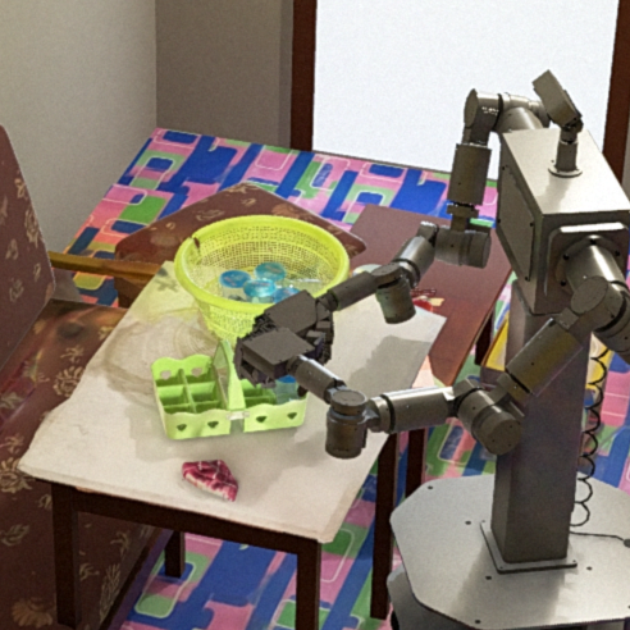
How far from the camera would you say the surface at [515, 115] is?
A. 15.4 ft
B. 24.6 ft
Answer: A
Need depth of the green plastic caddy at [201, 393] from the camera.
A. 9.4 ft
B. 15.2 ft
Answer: B
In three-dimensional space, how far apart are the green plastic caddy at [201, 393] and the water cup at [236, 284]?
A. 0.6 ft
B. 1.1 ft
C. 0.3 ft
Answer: B
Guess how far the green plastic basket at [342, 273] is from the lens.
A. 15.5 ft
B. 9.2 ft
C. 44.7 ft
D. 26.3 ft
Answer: A
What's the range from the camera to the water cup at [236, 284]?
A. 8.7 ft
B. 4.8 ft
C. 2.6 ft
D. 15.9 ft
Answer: D
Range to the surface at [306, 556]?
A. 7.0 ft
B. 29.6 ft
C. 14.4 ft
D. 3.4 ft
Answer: C
